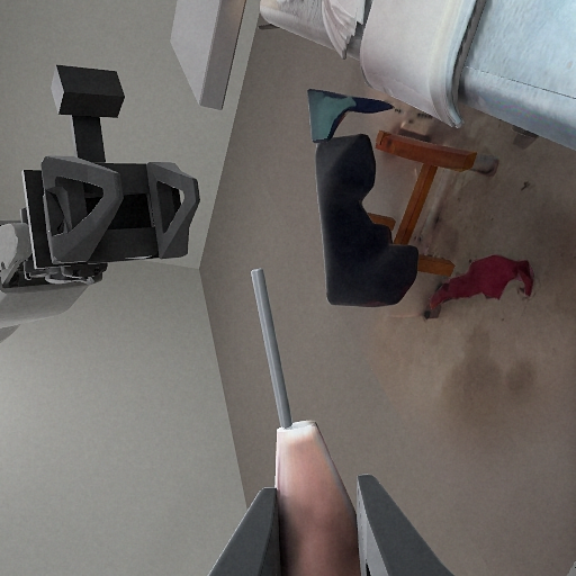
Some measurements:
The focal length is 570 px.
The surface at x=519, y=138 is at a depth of 136 cm.
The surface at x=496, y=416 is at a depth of 130 cm.
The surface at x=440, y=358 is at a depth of 154 cm.
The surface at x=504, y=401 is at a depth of 128 cm.
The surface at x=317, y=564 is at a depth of 11 cm.
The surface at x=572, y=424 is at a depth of 110 cm.
